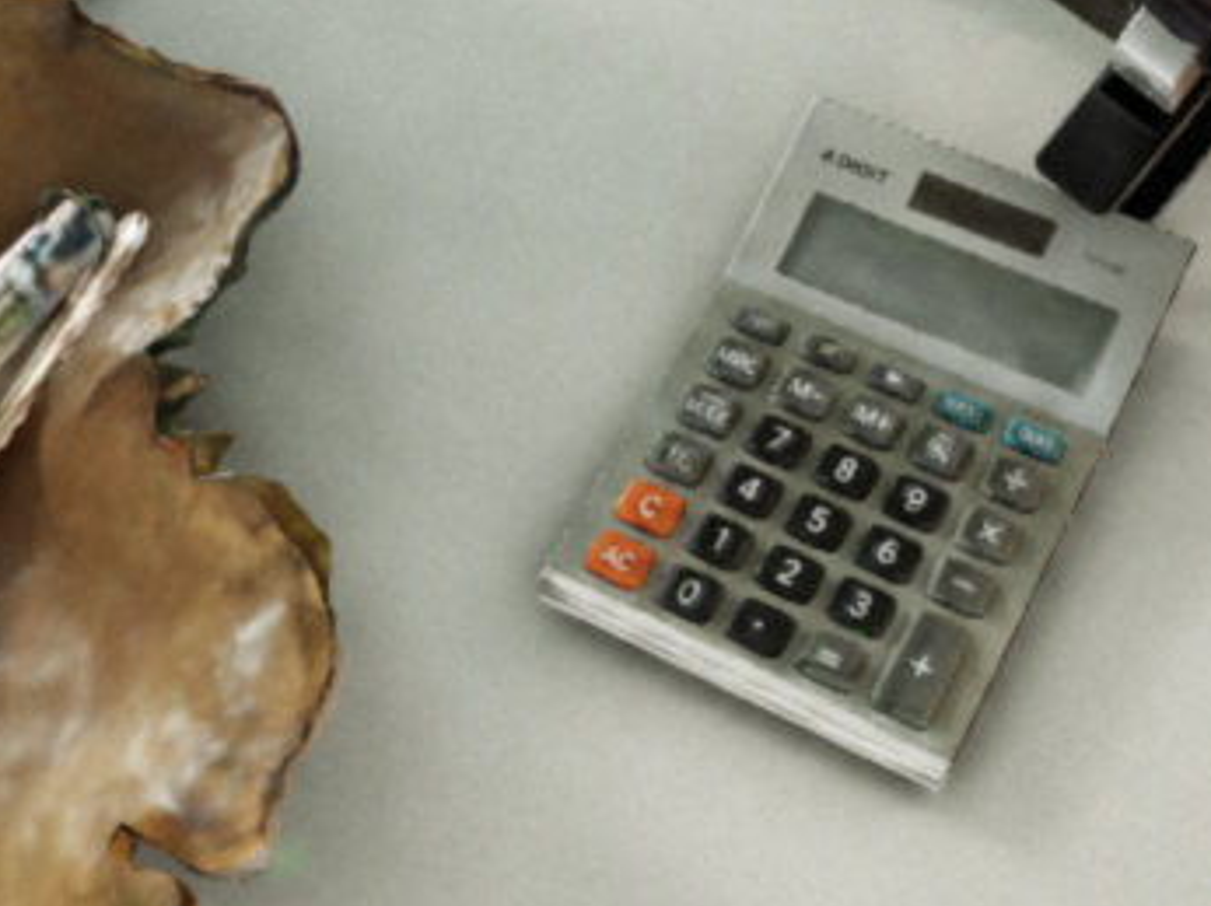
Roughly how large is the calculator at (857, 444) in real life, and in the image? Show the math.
True span ≈ 14.4 cm
Edges: (735, 695), (994, 164)
Span in the image = √((994 - 735)² + (695 - 164)²) = 591 px
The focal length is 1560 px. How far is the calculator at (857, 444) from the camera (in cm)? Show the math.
Distance from the camera = focal length × true span / span in the image = 1560 × 14.4 / 591 = 38.0 cm
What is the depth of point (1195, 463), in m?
0.376
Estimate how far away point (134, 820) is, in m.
0.289
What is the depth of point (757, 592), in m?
0.348
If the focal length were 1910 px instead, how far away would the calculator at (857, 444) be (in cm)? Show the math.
Distance from the camera = focal length × true span / span in the image = 1910 × 14.4 / 591 = 46.5 cm
